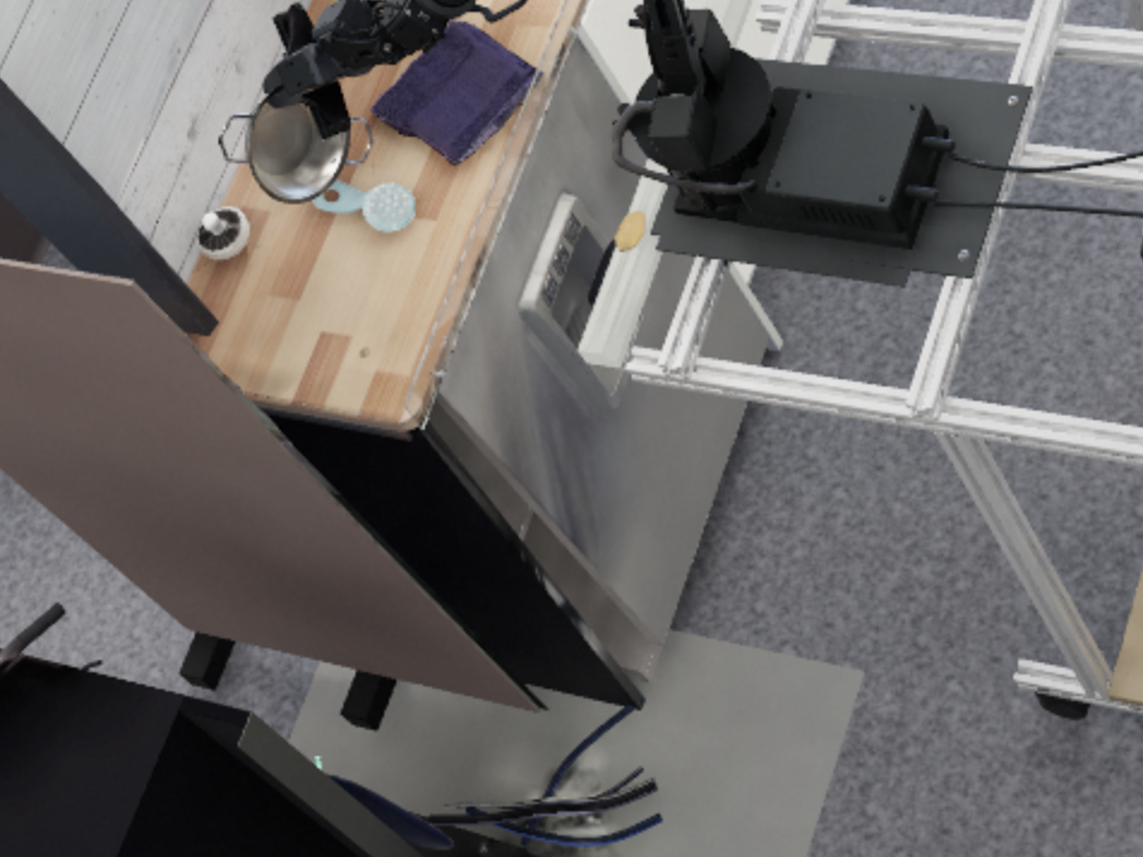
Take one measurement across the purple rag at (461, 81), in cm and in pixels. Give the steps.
Physical size ≈ 10.3 cm
Edge pixels: (422, 138), (492, 38)
Size in pixels = √((492 − 422)² + (138 − 38)²) = 122 px
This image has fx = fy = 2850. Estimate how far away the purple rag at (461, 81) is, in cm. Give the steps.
Depth = focal length × physical size / size in pixels = 2850 × 10.3 / 122 = 240.6 cm
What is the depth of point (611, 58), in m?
2.491
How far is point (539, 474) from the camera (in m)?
2.368
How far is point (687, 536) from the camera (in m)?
2.630
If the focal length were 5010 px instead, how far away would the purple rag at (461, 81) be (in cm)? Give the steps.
Depth = focal length × physical size / size in pixels = 5010 × 10.3 / 122 = 423.0 cm
